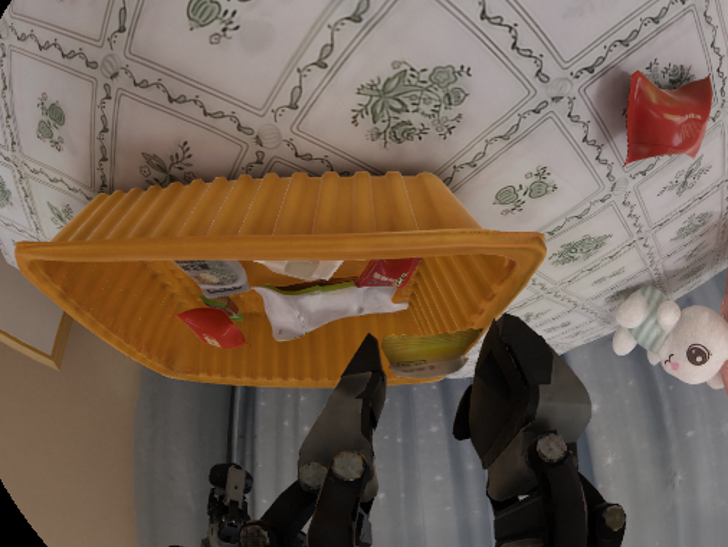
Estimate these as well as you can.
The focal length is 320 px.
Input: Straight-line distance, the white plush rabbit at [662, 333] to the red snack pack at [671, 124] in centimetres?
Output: 28.8
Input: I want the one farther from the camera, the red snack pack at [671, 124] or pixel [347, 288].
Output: pixel [347, 288]
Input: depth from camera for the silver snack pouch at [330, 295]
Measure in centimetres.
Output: 22.6
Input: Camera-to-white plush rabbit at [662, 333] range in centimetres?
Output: 23.8
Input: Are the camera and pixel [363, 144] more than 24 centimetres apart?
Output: No
